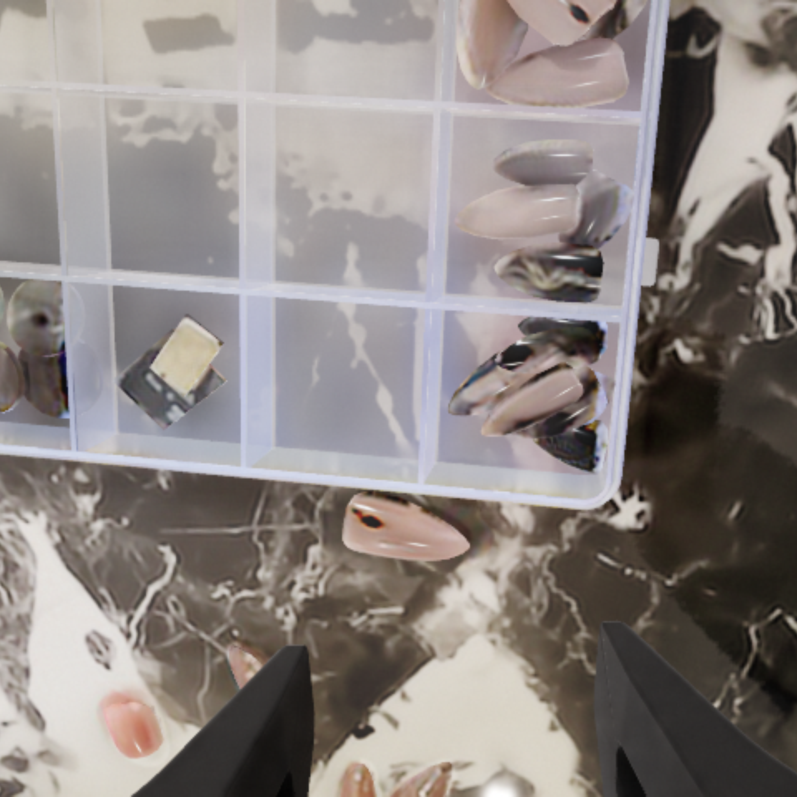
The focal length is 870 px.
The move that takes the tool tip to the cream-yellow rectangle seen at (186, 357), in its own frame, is 50 millimeters left, 14 millimeters up and 70 millimeters forward.
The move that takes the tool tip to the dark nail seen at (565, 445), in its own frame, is 21 millimeters right, 1 millimeter up and 57 millimeters forward.
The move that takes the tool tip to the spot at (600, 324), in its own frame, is 27 millimeters right, 23 millimeters up and 62 millimeters forward.
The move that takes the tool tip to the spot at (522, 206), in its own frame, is 13 millimeters right, 43 millimeters up and 68 millimeters forward.
